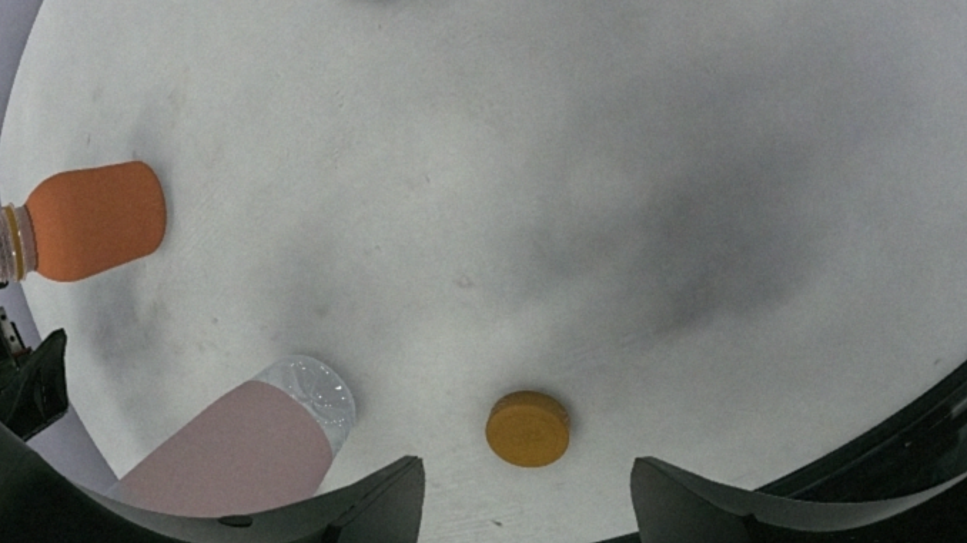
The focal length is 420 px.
Operator: how far to strafe and how far to raise or lower to aim at the orange bottle at (66, 231)
[mm]
Robot: left: 232 millimeters / up: 58 millimeters
Operator: How far do the arm's fingertips sit from the orange brown bottle cap? [mm]
Robot: 73 millimeters
Operator: What three-part shift, in the hand's frame, reaches the surface at (698, 466)? [mm]
Robot: right: 90 millimeters / down: 77 millimeters / forward: 40 millimeters
